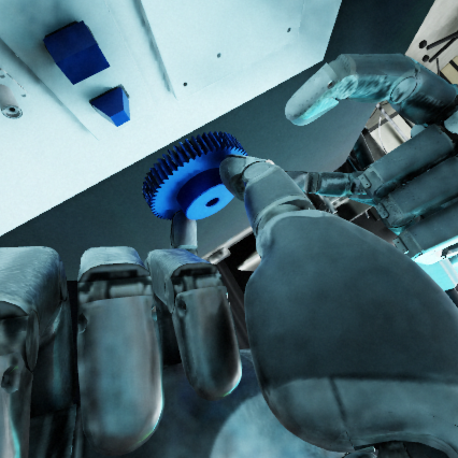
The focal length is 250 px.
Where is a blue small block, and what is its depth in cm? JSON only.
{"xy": [63, 49], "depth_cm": 11.6}
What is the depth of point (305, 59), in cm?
23.9
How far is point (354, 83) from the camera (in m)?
0.111
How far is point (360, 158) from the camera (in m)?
0.668
